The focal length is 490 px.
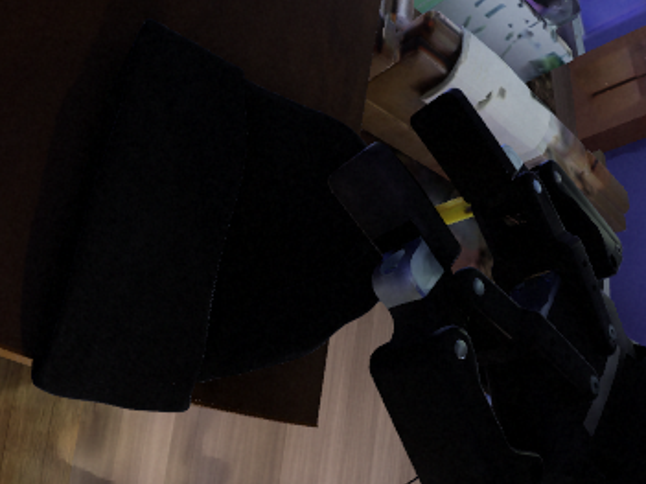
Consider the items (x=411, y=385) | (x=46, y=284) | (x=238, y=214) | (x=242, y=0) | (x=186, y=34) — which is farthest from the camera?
(x=242, y=0)

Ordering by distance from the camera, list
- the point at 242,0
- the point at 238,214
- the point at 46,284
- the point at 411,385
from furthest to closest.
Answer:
the point at 242,0 → the point at 238,214 → the point at 46,284 → the point at 411,385

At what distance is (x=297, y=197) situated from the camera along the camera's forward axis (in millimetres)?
272

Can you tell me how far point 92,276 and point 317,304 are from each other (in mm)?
108

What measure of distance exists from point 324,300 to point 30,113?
0.181 meters

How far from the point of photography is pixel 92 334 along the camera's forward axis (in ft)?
0.618

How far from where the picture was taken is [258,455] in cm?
178.8

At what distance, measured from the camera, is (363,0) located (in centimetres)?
40.1

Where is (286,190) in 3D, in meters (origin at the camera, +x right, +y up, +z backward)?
(-0.020, 0.028, -0.272)

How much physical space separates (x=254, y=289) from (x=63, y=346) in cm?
10.2

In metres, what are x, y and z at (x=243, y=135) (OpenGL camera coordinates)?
(-0.042, 0.056, -0.255)

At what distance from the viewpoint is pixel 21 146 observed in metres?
0.214

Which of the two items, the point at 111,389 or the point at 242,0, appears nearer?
the point at 111,389

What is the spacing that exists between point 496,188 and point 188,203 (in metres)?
0.137

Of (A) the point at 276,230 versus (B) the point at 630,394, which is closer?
(B) the point at 630,394

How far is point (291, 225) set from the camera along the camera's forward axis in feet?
0.870

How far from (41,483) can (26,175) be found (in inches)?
61.62

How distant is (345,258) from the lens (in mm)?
245

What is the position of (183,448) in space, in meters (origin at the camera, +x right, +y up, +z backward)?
(-0.511, -0.737, -1.626)

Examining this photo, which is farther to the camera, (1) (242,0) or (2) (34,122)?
(1) (242,0)

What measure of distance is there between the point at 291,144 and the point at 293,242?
2.33 inches

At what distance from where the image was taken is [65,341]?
0.598ft

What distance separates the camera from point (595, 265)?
0.177 metres
